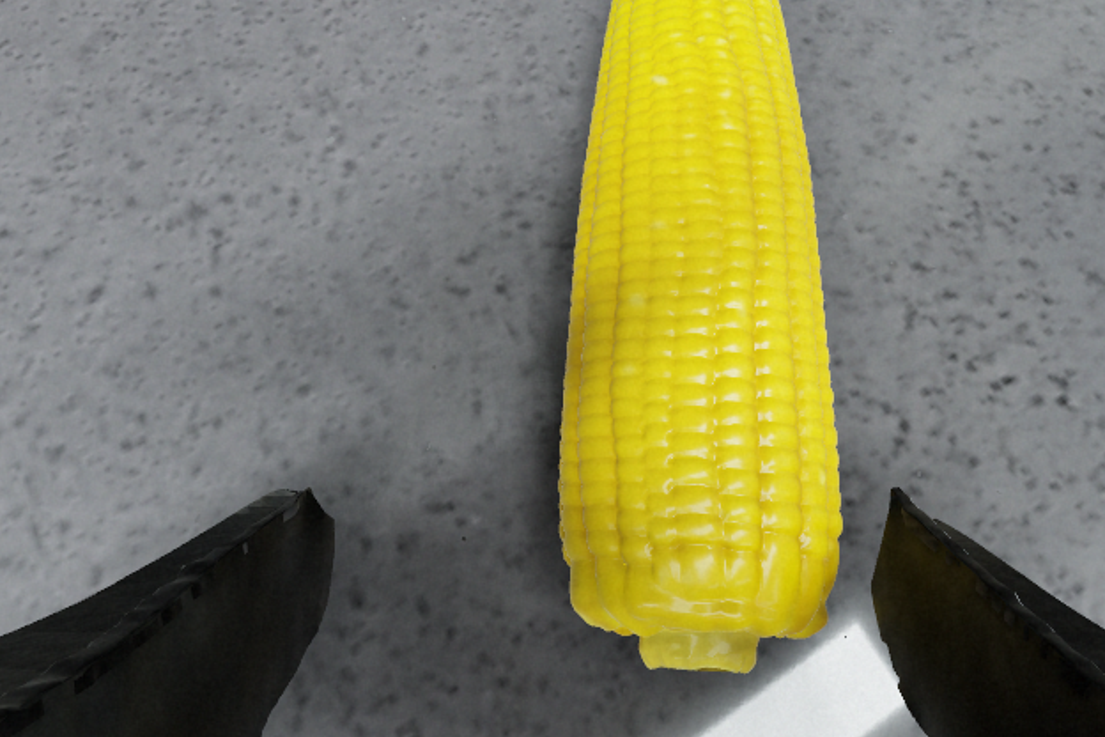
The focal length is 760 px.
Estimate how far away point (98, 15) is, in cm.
19.5
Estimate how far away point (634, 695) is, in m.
0.138
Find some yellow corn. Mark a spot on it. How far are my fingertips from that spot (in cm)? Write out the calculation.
Where the fingertips would meet: pixel (606, 547), depth ≈ 11.5 cm
Yellow corn: pixel (689, 50), depth ≈ 14.1 cm
Forward = object depth − fingertip depth = 14.1 − 11.5 = 2.6 cm
Right of the fingertips ≈ 1.6 cm
Down from the fingertips ≈ -8.2 cm
Distance = √(forward² + right² + down²) = √(2.6² + 1.6² + (-8.2)²) = 8.7 cm
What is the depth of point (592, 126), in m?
0.151
